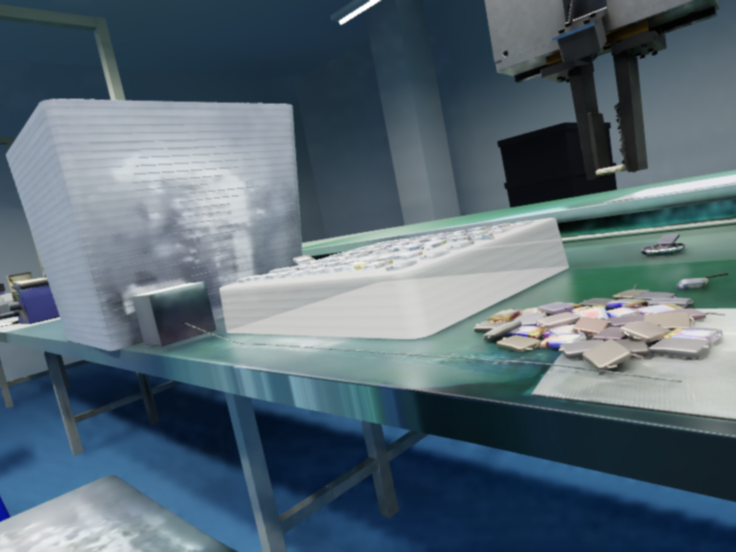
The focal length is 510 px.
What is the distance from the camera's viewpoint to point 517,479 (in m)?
1.49

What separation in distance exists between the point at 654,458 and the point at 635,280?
0.28 metres

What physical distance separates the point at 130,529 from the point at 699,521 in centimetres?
121.2

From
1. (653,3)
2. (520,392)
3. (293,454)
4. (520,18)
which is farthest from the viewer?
(293,454)

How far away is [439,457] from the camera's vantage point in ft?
5.68

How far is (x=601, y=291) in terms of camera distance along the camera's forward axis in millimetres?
416

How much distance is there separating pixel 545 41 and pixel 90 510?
2.407 ft

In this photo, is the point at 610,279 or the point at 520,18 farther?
the point at 610,279

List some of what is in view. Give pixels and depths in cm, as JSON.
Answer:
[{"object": "small whitish chips", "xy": [327, 265], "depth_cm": 54.6}]

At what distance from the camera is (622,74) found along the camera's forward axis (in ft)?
1.08

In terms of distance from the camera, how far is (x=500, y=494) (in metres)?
1.43

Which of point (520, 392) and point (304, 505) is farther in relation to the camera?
point (304, 505)

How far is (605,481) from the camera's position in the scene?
137.8cm

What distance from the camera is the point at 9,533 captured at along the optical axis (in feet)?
2.16

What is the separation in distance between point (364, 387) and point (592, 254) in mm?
444

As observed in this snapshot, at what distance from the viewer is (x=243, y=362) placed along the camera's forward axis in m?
0.43

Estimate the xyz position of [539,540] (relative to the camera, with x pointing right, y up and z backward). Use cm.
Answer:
(41.8, -64.4, -121.1)

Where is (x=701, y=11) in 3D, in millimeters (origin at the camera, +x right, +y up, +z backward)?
(214, 169, -309)
